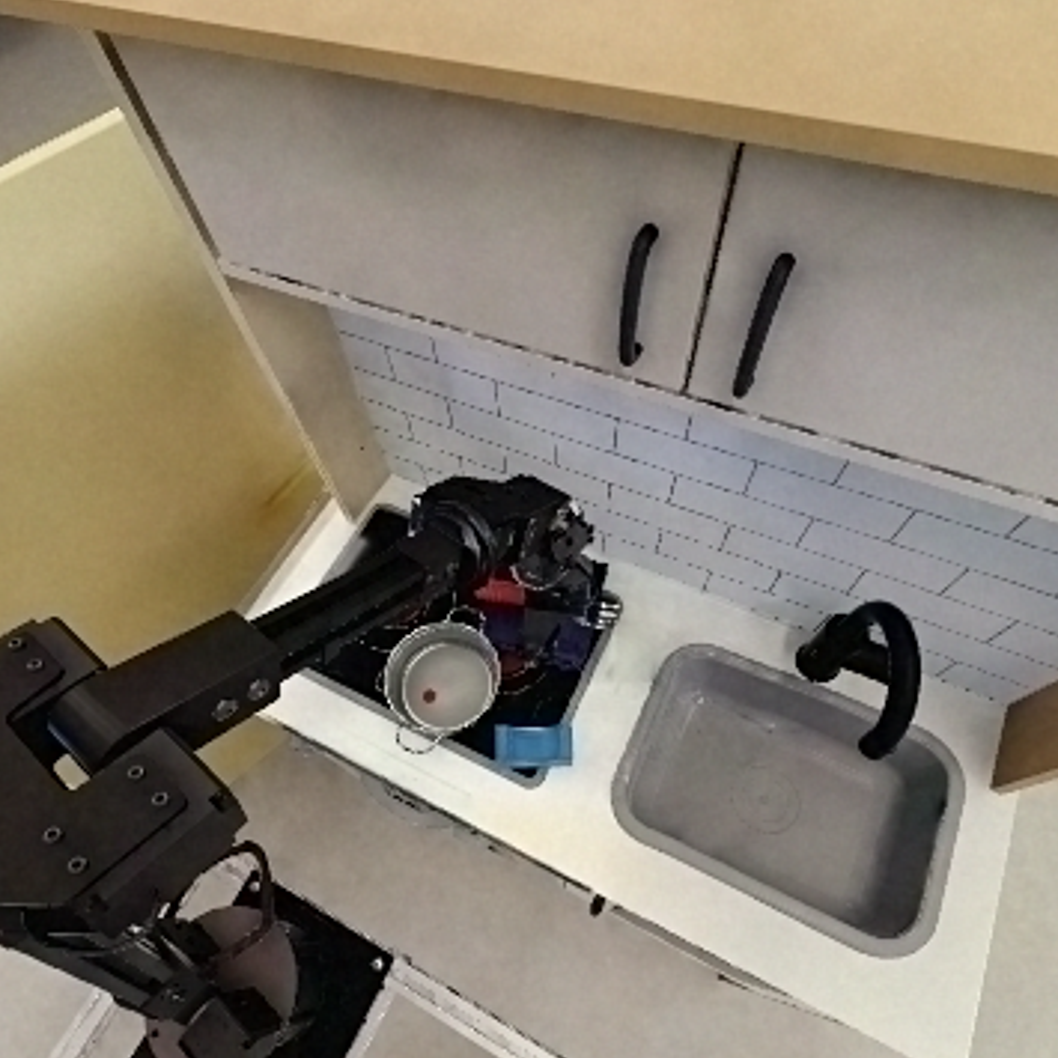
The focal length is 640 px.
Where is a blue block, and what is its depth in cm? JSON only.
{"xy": [558, 743], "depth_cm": 51.0}
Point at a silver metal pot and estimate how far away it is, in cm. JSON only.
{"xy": [406, 672], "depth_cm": 57.6}
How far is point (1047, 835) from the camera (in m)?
1.08
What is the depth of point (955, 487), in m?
0.28
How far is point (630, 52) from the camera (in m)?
0.20
